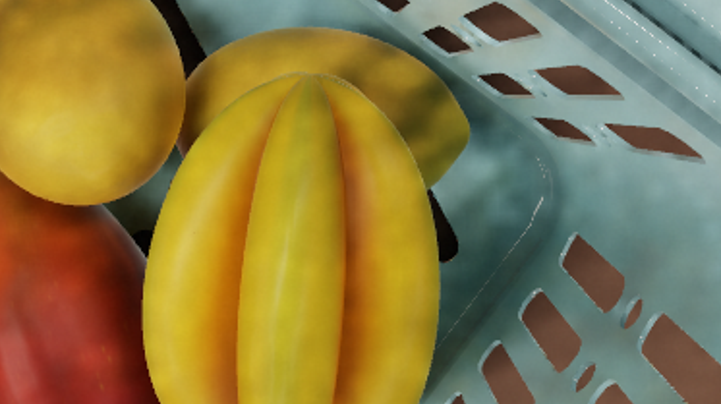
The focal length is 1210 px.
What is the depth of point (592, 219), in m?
0.334
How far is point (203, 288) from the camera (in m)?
0.281
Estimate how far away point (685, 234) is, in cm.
26.4
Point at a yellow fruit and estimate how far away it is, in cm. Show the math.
Location: (325, 335)
Opposite edges: (145, 283), (440, 283)
Size in pixels = 440 − 145 = 295 px
Real size ≈ 6.9 cm
Depth = focal length × real size / size in pixels = 1210 × 6.9 / 295 = 28.3 cm
